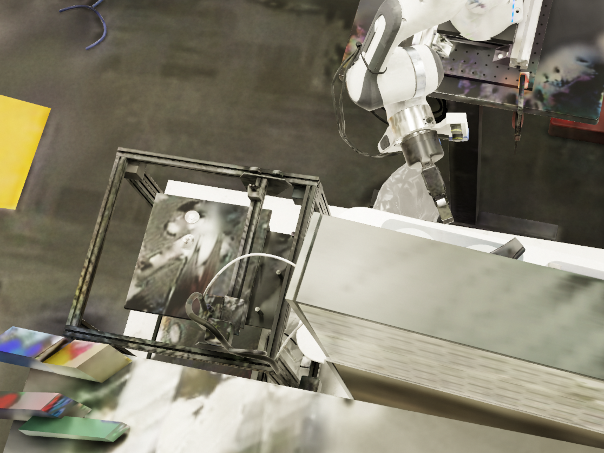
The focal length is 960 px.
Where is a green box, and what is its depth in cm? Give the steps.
Location: (89, 425)
Edge pixels: (23, 423), (124, 431)
Size in pixels = √((124 − 23)² + (431 − 423)²) = 101 px
Real size ≈ 17.1 cm
Depth = focal length × real size / size in pixels = 960 × 17.1 / 101 = 162.5 cm
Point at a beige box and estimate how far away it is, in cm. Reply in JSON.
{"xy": [97, 364], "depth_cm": 166.4}
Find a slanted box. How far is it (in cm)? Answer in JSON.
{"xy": [16, 409], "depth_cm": 160.1}
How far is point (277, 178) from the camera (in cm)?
180.0
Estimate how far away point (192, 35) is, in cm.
351.2
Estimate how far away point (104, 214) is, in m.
1.85
